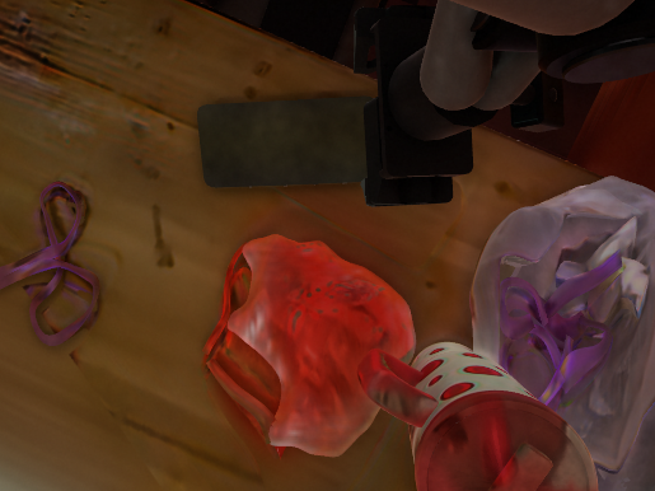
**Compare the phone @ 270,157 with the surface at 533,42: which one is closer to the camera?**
surface at 533,42

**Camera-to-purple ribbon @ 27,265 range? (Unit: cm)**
57.2

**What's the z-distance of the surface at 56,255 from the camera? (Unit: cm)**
56.5

